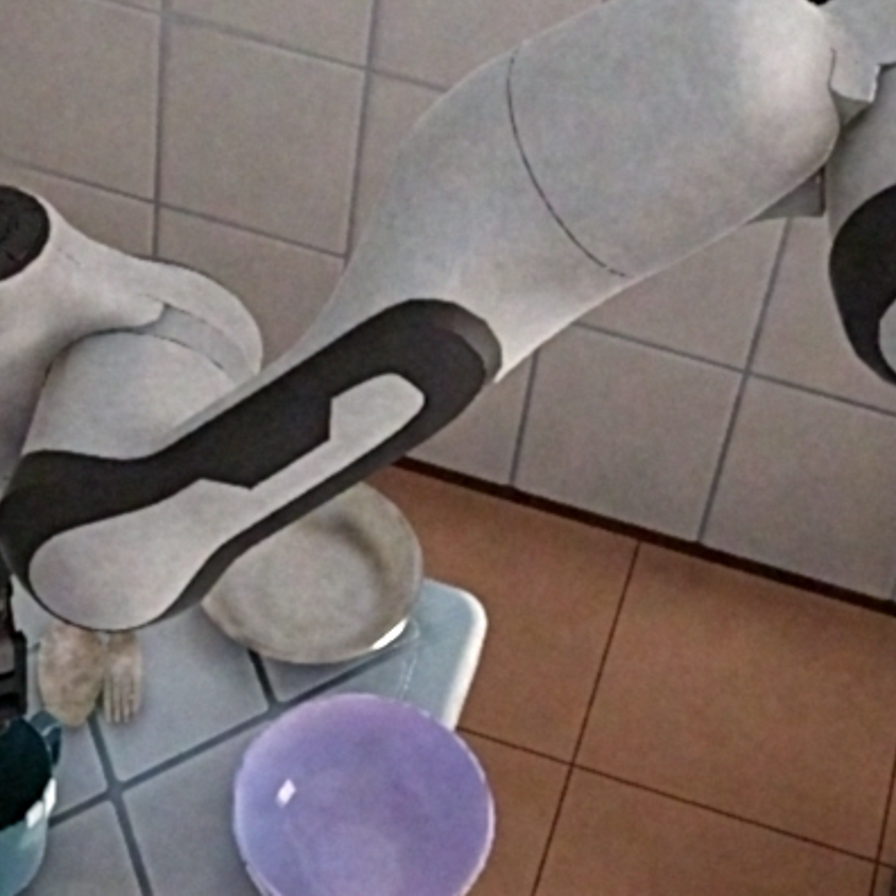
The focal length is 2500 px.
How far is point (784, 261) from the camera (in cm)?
231.1
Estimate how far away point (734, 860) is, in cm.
235.5
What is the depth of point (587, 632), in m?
2.533
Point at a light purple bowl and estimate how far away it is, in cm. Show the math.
Location: (367, 820)
Opposite edges: (230, 795), (490, 795)
Size in pixels = 490 - 230 = 260 px
Physical size ≈ 14.8 cm
Depth = focal length * physical size / size in pixels = 2500 * 14.8 / 260 = 142.3 cm
